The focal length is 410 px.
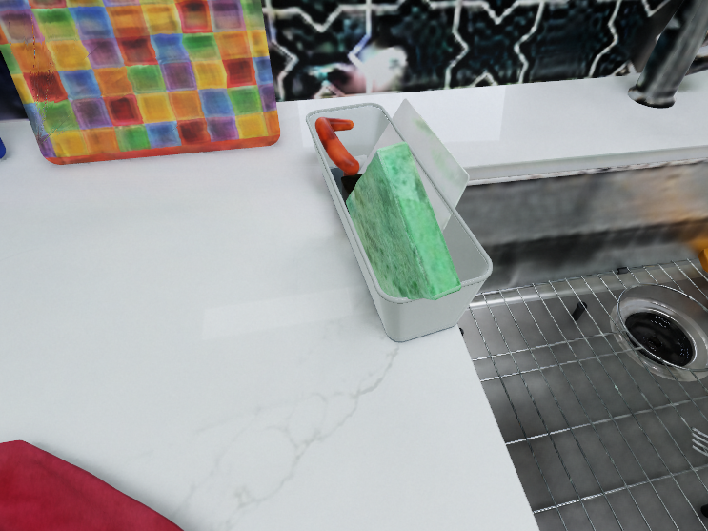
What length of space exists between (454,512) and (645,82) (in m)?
0.549

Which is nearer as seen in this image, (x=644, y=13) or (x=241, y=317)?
(x=241, y=317)

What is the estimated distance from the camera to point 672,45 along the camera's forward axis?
433 millimetres

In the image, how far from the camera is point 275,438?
0.247 meters

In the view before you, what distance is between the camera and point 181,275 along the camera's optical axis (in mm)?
326

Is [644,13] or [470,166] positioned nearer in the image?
[470,166]

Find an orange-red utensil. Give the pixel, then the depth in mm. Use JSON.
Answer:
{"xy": [329, 126], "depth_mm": 344}

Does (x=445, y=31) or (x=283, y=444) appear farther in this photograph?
(x=445, y=31)

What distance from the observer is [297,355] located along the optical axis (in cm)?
27.9

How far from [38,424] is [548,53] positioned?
2.058 feet

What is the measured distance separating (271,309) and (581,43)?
0.527m

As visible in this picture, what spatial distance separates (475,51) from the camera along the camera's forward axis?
19.11 inches

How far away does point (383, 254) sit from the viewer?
24.6 centimetres

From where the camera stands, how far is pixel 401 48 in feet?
1.540

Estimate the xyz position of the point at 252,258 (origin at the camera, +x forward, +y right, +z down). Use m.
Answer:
(0.334, -0.081, -0.007)

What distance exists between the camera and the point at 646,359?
0.536 m

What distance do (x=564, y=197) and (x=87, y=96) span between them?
51.8cm

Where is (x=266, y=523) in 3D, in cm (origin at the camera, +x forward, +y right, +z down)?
(22.1, -4.3, 12.8)
